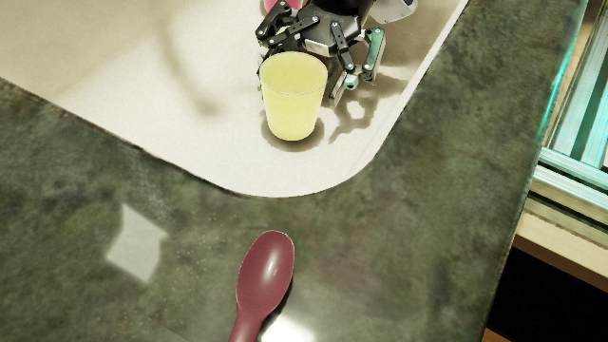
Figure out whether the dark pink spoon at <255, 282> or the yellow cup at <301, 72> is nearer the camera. The dark pink spoon.
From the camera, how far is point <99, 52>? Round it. 23 in.
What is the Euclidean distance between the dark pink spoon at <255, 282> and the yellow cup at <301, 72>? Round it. 15 in.
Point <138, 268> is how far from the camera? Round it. 10 in.
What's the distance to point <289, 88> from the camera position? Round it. 24 in.
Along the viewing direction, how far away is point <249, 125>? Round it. 24 in.
